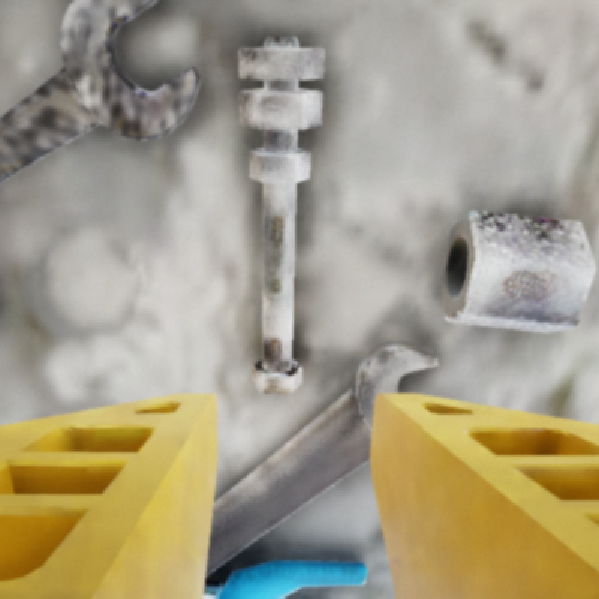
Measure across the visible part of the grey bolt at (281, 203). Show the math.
Real span: about 6.8 cm
Edges: (281, 37), (281, 394)
Span in the image = 394 - 37 = 357 px
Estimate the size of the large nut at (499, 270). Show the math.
Real span: about 2.6 cm
Edges: (443, 264), (591, 280)
Span in the image = sqrt((591 - 443)^2 + (280 - 264)^2) = 149 px
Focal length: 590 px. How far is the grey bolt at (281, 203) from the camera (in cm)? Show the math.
Distance = focal length * real span / span in the image = 590 * 6.8 / 357 = 11.2 cm
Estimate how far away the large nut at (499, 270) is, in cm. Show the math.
Distance = focal length * real span / span in the image = 590 * 2.6 / 149 = 10.3 cm
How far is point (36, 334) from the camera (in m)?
0.13
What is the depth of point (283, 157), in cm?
10.4
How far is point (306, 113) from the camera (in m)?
0.10
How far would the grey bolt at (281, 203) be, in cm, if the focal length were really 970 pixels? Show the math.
Distance = focal length * real span / span in the image = 970 * 6.8 / 357 = 18.5 cm
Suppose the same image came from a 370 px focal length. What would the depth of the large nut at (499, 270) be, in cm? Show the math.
Distance = focal length * real span / span in the image = 370 * 2.6 / 149 = 6.5 cm
